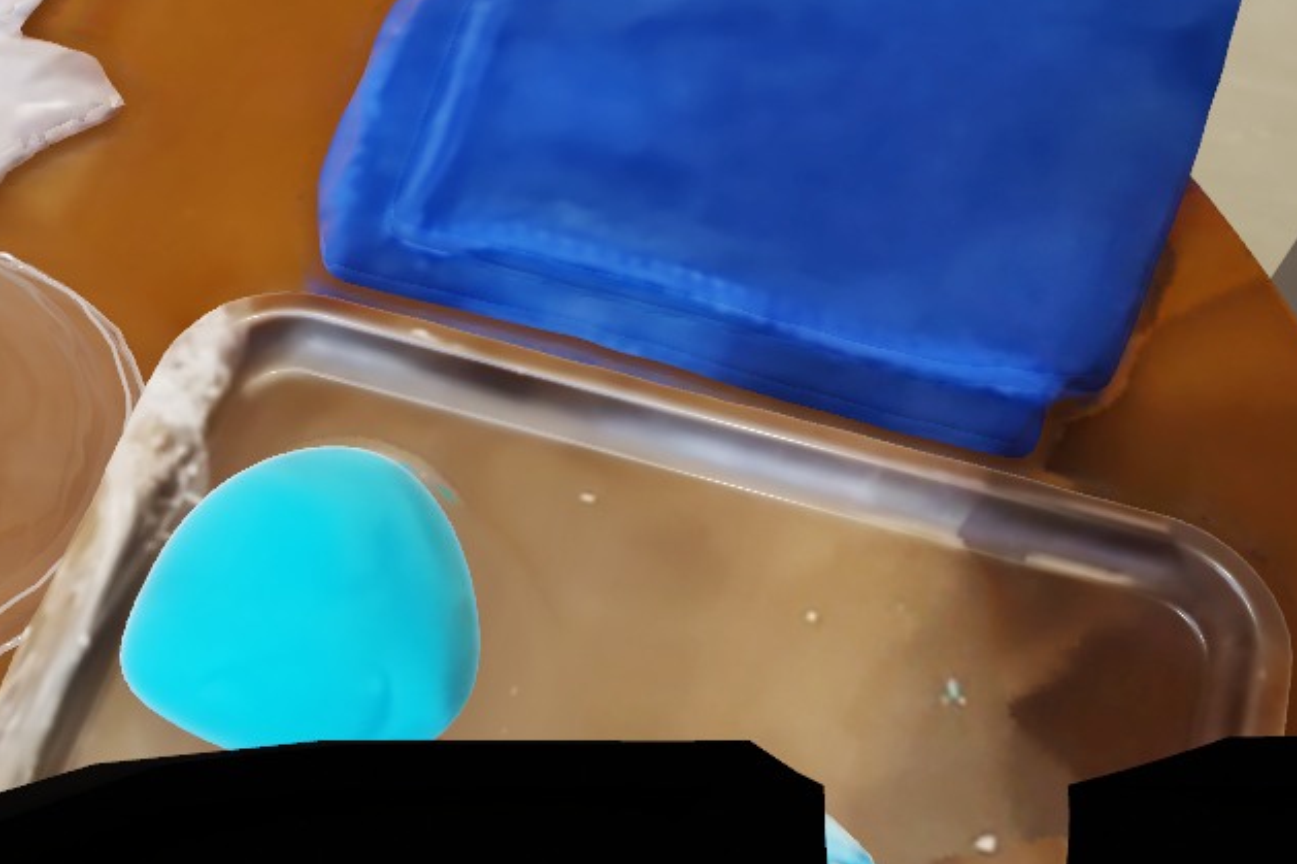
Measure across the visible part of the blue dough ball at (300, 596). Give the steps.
True size ≈ 5.2 cm
Endpoints: (134, 605), (472, 588)
Apparent size = √((472 − 134)² + (605 − 588)²) = 338 px
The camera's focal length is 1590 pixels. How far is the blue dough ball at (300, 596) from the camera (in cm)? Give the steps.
Distance = focal length × true size / apparent size = 1590 × 5.2 / 338 = 24.5 cm
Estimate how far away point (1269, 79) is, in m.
1.304
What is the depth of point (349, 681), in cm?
23.6
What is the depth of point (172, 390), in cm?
28.3
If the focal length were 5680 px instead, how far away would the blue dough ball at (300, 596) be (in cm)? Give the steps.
Distance = focal length × true size / apparent size = 5680 × 5.2 / 338 = 87.4 cm
